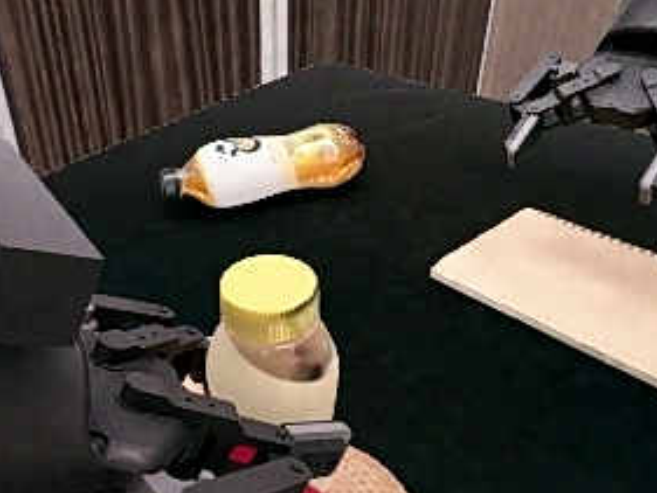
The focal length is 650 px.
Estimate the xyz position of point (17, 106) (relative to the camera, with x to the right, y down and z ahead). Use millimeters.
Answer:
(-605, -274, 1200)

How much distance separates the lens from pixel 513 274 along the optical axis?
0.578 metres

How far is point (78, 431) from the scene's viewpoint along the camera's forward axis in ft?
0.601

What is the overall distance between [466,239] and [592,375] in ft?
0.611

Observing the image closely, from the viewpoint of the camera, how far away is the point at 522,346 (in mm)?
514

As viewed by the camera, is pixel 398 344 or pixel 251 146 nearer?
pixel 398 344

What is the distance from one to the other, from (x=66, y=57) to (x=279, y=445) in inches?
44.46

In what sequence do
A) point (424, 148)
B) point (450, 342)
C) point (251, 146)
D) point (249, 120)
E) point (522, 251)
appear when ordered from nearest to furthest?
1. point (450, 342)
2. point (522, 251)
3. point (251, 146)
4. point (424, 148)
5. point (249, 120)

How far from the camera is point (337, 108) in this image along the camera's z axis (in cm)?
91.6

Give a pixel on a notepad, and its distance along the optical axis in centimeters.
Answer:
(566,300), 55.0 centimeters

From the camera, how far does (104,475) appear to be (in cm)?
19.3

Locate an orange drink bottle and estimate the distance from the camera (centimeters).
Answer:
(211, 181), 63.5 centimeters

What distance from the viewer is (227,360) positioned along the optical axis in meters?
0.255

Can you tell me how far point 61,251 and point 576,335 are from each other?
1.472 ft

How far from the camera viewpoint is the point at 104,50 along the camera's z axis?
46.31 inches

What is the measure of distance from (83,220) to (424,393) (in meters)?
0.392

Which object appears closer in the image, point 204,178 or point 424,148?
point 204,178

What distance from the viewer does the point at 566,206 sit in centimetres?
69.7

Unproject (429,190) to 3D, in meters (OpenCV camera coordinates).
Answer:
(0.105, -0.060, 0.720)
